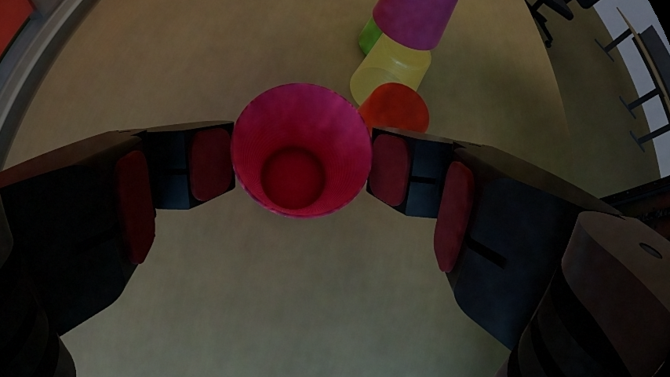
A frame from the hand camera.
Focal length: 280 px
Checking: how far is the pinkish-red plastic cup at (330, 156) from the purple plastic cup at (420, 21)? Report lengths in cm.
Roughly 14.9 cm.

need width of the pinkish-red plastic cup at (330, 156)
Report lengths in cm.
Roughly 7.7 cm.

